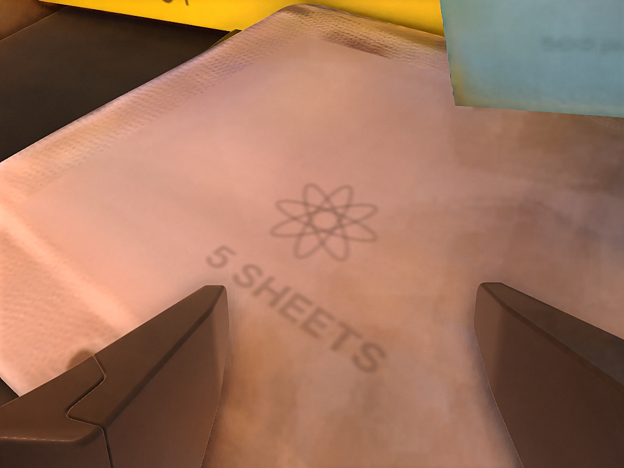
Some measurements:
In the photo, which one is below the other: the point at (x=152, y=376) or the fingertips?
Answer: the point at (x=152, y=376)
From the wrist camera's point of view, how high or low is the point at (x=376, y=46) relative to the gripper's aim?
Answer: up 4.3 centimeters
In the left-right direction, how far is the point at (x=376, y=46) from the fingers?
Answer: right 1.6 centimeters
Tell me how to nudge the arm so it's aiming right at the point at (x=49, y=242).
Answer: left 7.5 centimeters, up 0.0 centimeters
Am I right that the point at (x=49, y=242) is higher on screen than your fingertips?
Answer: yes
